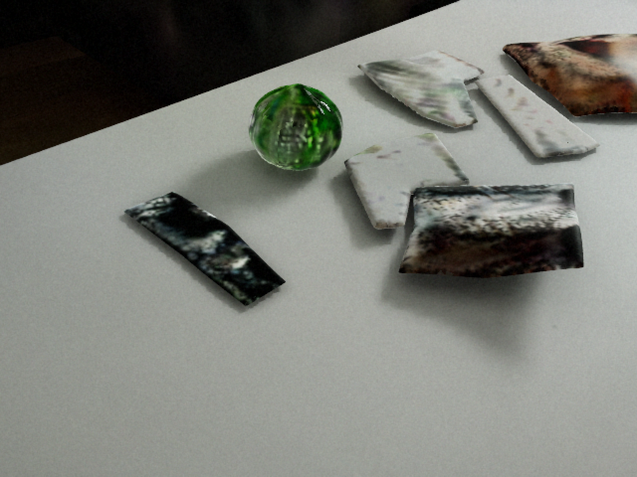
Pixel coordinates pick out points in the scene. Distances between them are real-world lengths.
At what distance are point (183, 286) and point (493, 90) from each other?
0.34m

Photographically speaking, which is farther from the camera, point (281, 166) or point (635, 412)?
point (281, 166)

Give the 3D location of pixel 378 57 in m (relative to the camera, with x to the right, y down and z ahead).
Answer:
(0.057, -0.172, 0.627)

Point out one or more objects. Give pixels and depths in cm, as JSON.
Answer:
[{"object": "flat strip", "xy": [228, 270], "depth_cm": 36.2}, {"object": "white flat wrapper", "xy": [428, 76], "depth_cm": 56.7}, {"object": "green ball", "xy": [304, 143], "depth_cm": 42.5}, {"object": "whitish flat slab", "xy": [402, 161], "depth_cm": 45.8}]

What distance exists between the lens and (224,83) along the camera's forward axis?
67.81 inches

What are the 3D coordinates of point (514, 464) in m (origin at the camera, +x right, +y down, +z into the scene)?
(0.084, 0.097, 0.283)

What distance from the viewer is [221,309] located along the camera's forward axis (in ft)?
1.13

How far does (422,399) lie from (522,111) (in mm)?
318

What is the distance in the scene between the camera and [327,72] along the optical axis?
1.939ft

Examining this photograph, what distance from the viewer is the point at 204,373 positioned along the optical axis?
12.21 inches

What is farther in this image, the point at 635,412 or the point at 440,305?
the point at 440,305

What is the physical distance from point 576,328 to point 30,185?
336 millimetres

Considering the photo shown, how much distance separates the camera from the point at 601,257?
40.3 cm

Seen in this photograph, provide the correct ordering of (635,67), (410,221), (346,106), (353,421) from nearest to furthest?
(353,421) < (410,221) < (346,106) < (635,67)

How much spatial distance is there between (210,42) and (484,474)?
1577mm

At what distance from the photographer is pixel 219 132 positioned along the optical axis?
1.609 ft

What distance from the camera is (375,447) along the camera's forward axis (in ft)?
0.93

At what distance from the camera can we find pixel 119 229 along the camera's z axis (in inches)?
15.41
